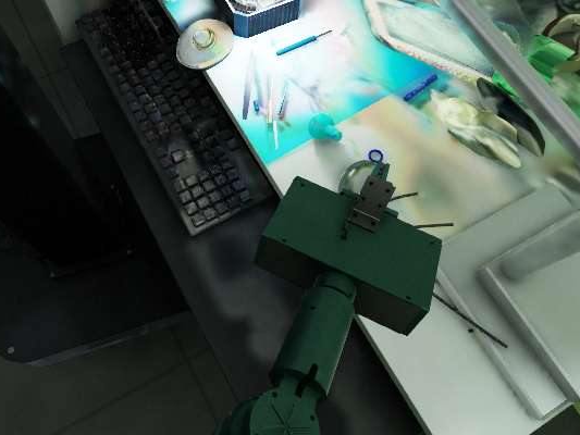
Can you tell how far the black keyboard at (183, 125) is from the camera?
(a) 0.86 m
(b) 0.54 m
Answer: (a)
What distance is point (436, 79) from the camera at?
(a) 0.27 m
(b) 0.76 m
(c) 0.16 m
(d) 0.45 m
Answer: (b)
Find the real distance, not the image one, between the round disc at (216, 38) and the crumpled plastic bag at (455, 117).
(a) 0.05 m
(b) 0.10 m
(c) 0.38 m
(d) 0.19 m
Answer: (c)
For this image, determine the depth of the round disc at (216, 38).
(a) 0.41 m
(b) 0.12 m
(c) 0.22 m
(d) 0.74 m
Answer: (d)
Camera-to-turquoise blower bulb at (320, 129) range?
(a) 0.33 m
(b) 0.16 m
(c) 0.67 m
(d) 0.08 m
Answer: (c)
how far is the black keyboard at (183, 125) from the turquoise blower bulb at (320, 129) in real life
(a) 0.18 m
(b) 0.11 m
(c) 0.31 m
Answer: (c)
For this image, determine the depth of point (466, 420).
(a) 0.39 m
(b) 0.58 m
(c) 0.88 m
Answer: (b)
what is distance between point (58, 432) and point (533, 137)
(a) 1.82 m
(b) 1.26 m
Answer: (b)
